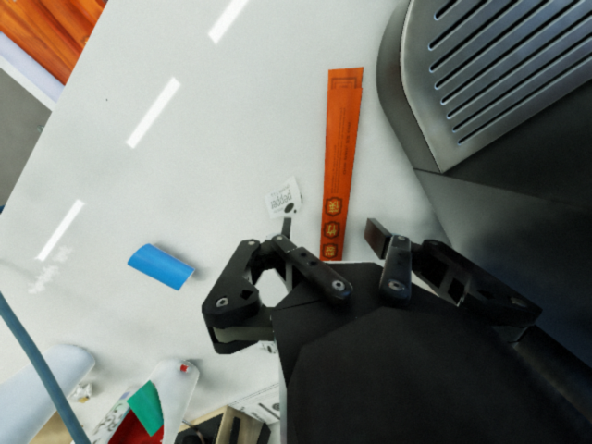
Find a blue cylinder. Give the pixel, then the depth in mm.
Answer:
(146,258), 192 mm

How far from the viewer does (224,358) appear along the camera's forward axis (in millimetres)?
308

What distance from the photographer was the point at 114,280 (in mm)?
239

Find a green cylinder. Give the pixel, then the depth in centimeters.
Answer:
(149, 401), 25.3 centimeters

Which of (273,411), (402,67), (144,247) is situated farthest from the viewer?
(273,411)

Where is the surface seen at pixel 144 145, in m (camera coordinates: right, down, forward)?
(-0.147, -0.074, 0.168)

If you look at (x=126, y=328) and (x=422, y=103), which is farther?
(x=126, y=328)

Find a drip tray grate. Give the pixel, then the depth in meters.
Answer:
[418,61], 0.106 meters

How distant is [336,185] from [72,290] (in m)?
0.394

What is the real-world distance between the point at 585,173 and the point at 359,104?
0.418ft

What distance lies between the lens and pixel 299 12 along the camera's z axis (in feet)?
0.420

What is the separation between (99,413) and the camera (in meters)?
0.412

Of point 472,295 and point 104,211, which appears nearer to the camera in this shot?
point 472,295

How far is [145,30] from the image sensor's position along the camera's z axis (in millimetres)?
134

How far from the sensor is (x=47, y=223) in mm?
205

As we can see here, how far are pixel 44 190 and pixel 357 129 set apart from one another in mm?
333

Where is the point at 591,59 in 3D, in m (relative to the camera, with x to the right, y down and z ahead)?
(0.177, -0.097, 0.104)

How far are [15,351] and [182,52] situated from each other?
23.22 inches

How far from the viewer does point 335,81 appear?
0.142 metres

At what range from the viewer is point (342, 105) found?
0.145 meters
